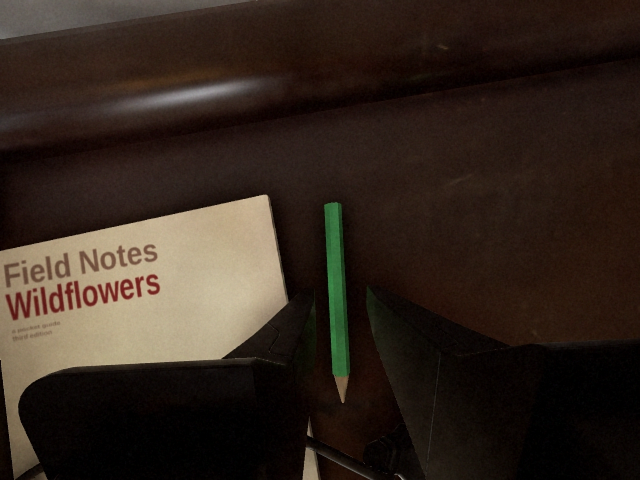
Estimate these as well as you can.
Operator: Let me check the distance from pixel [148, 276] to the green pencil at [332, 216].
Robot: Approximately 3.3 inches.
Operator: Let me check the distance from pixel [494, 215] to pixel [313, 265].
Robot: Approximately 3.5 inches.
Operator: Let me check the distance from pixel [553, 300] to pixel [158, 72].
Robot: Approximately 7.8 inches.
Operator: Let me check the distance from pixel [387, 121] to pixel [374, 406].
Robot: Approximately 5.3 inches.
